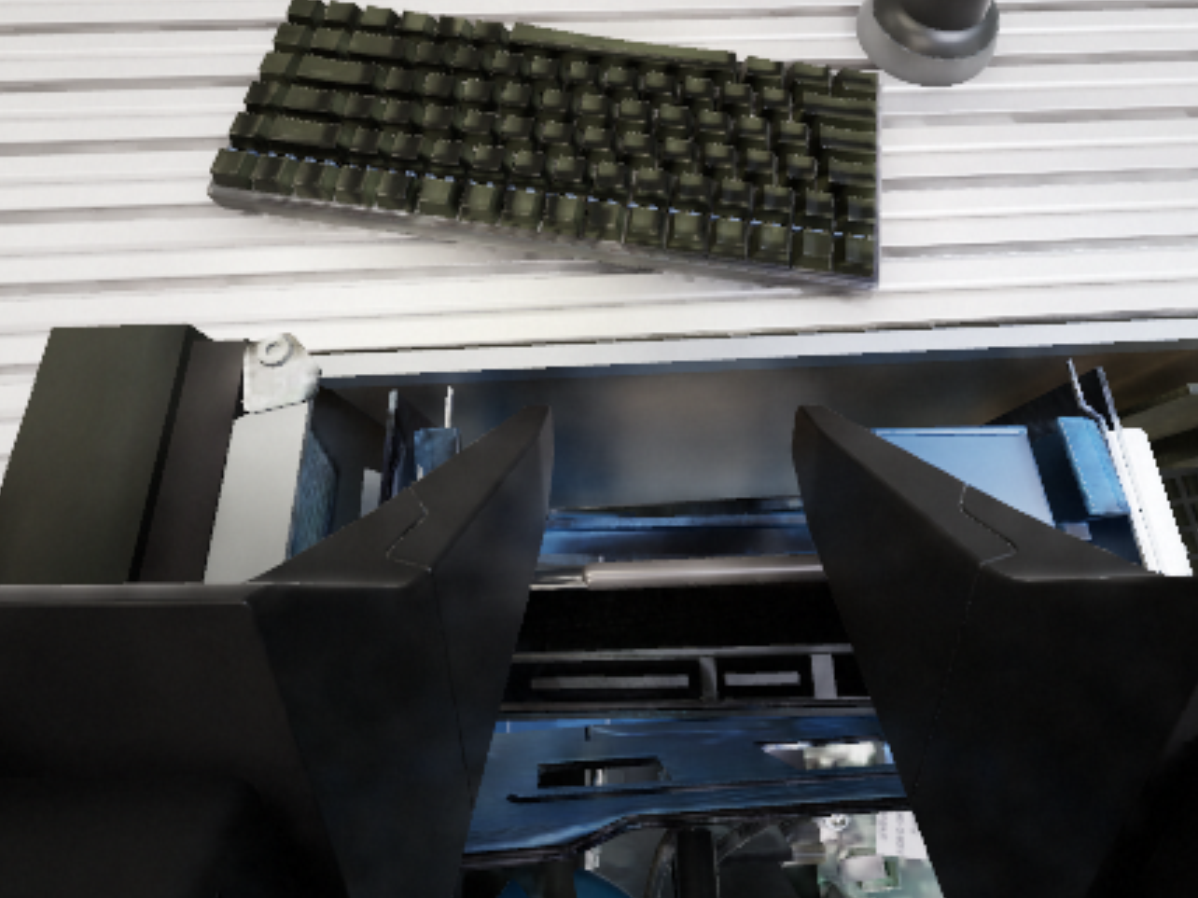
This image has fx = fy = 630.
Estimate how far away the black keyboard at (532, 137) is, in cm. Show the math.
True span ~ 30.1 cm
Opposite edges: (246, 97), (881, 187)
Apparent span = sqrt((881 - 246)**2 + (187 - 97)**2) = 641 px
Depth = focal length * true span / apparent span = 630 * 30.1 / 641 = 29.6 cm
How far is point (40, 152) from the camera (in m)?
0.323
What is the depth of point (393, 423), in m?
0.102
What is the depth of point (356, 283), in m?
0.303
